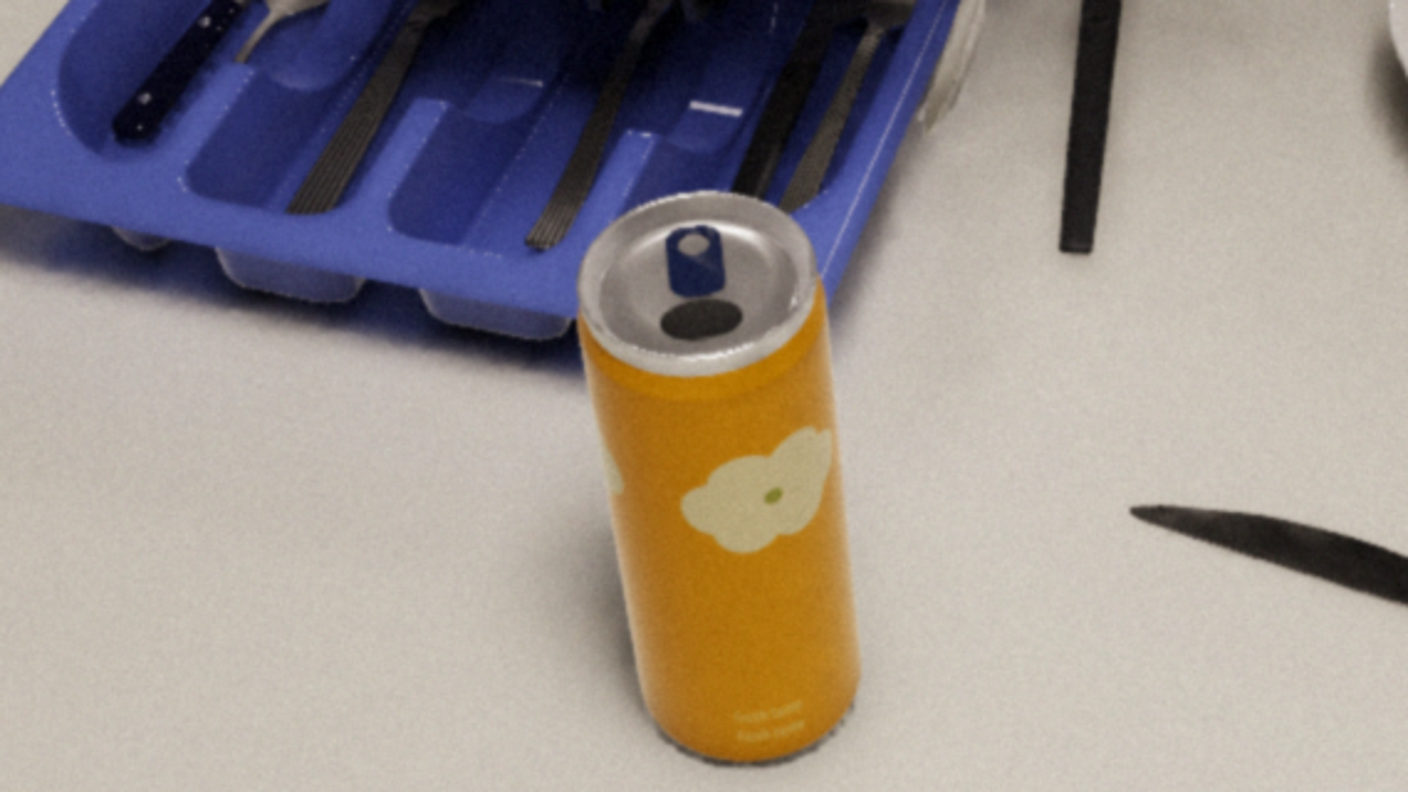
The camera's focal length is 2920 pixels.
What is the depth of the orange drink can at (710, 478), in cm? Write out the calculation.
Physical size ≈ 5.7 cm
Edge pixels: (606, 496), (841, 457)
Size in pixels = √((841 - 606)² + (496 - 457)²) = 238 px
Depth = focal length · physical size / size in pixels = 2920 · 5.7 / 238 = 69.9 cm
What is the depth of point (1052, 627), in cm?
76.3
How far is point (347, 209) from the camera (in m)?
0.854
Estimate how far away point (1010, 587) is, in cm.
77.5
